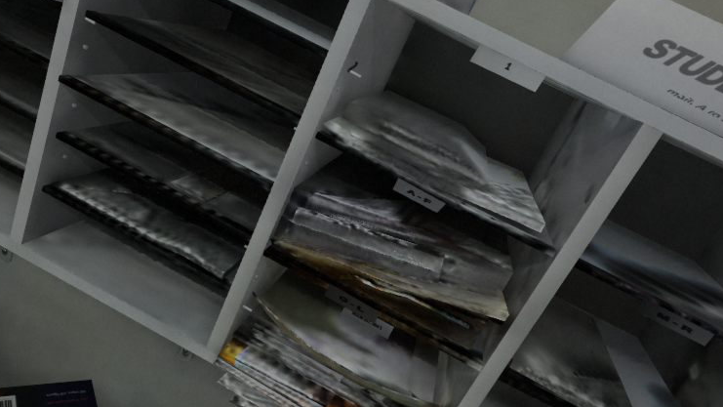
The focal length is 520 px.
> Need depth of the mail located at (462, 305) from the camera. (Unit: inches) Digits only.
17.7
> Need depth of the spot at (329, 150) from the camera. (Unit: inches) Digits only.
22.3
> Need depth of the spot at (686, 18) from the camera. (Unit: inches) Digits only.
16.6
